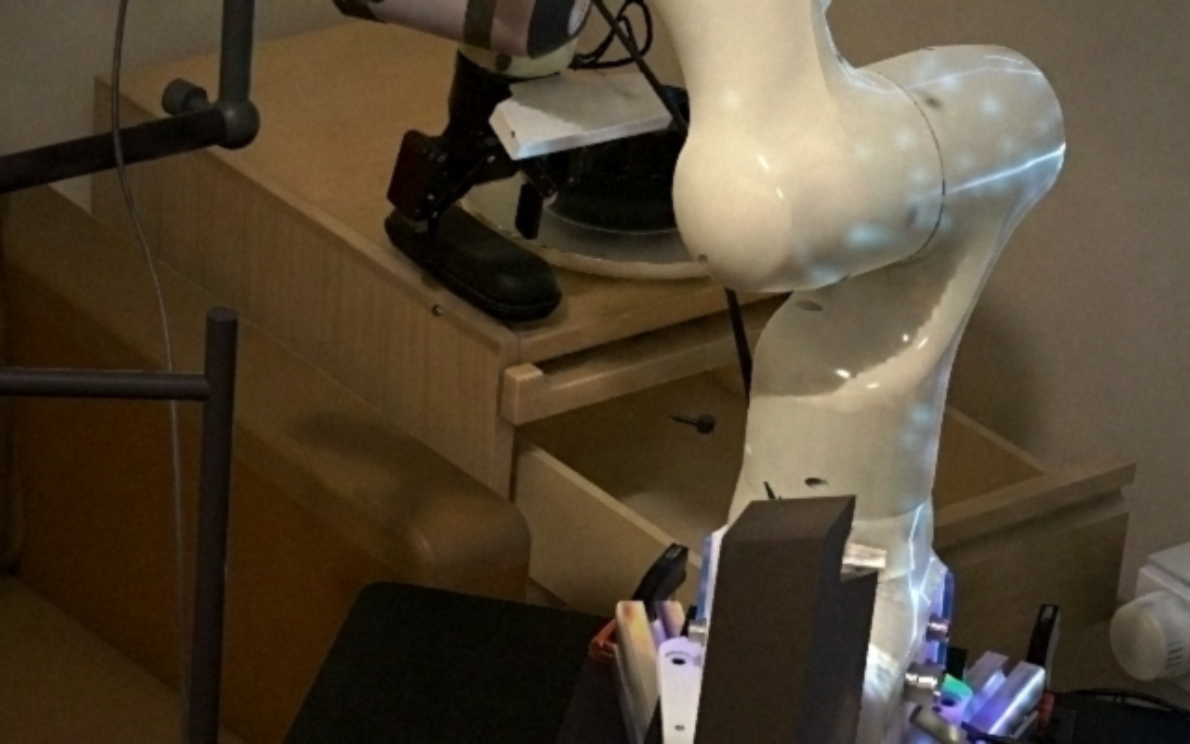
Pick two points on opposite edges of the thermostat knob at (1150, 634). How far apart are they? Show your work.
Actual size ≈ 6.2 cm
Opposite edges: (1150, 593), (1150, 680)
Size in pixels = 680 - 593 = 87 px
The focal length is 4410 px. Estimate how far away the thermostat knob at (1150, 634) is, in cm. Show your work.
Distance = focal length · actual size / size in pixels = 4410 · 6.2 / 87 = 314.3 cm
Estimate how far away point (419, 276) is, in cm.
324.6
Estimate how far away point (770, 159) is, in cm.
235.0
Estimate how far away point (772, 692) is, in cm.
232.2
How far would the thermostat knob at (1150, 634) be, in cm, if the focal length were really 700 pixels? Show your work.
Distance = focal length · actual size / size in pixels = 700 · 6.2 / 87 = 49.9 cm
